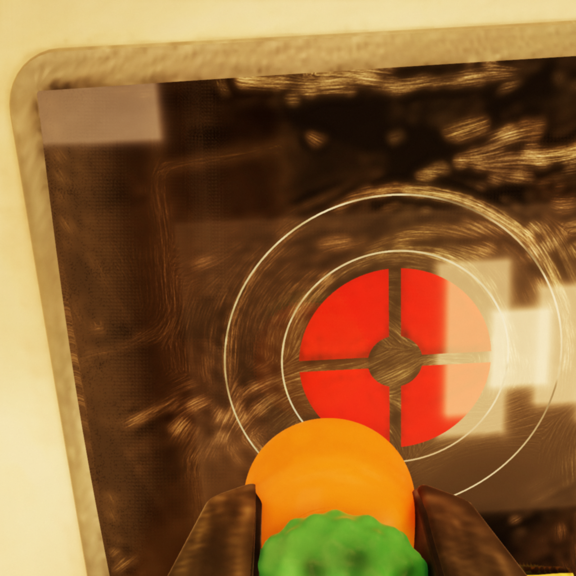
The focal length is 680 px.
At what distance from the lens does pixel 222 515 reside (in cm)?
12.4

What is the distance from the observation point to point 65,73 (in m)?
0.157

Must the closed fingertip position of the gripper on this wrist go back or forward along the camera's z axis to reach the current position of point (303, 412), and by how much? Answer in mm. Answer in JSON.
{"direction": "forward", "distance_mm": 44}

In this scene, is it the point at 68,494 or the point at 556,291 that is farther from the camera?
the point at 68,494

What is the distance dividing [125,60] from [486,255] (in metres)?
0.099

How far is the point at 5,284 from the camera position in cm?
17.7

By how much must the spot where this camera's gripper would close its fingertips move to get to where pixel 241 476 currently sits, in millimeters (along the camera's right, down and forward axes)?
(-22, 3, 49)

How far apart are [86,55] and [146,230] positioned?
43 millimetres

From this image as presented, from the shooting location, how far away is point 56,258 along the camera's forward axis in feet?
0.560

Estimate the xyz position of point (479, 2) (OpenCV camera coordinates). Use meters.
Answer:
(0.044, -0.066, 0.158)

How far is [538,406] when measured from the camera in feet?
0.606

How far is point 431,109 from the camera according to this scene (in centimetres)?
16.1

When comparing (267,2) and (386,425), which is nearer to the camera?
(267,2)

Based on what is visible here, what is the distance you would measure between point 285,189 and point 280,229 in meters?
0.010

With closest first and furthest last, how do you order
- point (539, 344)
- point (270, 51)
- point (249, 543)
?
point (249, 543) → point (270, 51) → point (539, 344)

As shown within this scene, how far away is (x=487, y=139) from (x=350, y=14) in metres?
0.044

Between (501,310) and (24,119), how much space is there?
127mm

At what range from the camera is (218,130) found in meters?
0.162

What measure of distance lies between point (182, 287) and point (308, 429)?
5.4 centimetres

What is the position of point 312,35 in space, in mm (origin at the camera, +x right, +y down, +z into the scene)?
(6, -58, 158)

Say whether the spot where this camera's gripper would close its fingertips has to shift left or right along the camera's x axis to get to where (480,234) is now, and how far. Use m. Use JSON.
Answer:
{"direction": "right", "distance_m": 0.039}

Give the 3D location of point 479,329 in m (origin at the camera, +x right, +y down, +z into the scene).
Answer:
(0.050, 0.011, 0.178)

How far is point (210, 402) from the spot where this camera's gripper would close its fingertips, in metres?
0.055

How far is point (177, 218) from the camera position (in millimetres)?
168

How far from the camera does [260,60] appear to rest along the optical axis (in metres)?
0.157

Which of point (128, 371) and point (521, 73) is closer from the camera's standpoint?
point (521, 73)

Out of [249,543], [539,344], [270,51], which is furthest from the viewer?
[539,344]
